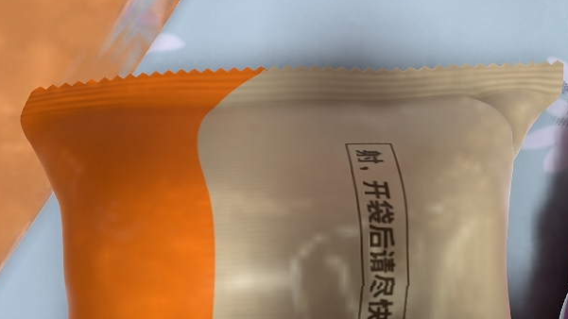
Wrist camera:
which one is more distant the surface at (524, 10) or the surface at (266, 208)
The surface at (524, 10)
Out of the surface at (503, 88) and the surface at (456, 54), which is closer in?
The surface at (503, 88)
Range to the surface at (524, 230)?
Roughly 0.13m
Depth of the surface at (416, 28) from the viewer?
Roughly 0.13m
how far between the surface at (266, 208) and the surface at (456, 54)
Roughly 0.08m
